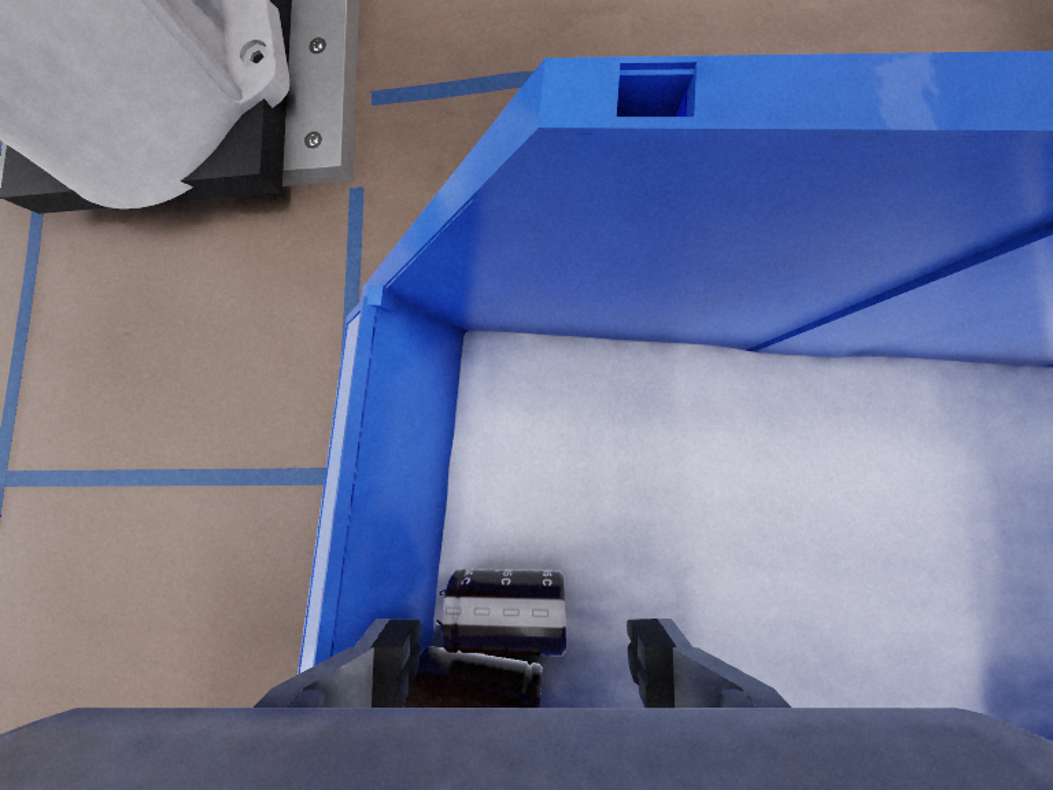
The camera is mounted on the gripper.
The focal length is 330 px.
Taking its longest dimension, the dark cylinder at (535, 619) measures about 46mm.
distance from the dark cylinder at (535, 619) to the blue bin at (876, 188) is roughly 146mm
